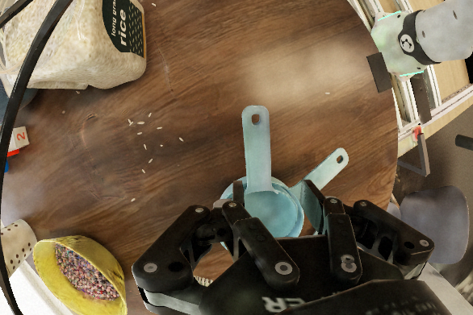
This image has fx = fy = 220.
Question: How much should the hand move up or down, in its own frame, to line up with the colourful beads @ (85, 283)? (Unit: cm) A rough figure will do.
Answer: down 21

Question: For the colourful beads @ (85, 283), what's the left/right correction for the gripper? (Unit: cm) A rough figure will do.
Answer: left 28

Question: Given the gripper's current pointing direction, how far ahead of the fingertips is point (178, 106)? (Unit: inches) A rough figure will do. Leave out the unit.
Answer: 3

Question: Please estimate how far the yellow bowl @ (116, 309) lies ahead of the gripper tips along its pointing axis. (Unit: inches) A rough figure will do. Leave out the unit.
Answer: 1

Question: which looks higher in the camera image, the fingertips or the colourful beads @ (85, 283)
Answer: The fingertips

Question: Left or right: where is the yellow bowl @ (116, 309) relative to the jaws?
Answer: left

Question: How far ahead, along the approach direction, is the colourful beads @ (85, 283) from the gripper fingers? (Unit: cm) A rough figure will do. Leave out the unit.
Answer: 4

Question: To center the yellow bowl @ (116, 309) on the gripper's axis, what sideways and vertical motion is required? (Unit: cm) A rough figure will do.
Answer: left 22 / down 24

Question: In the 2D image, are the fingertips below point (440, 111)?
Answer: Yes

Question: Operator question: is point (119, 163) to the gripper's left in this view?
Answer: Yes

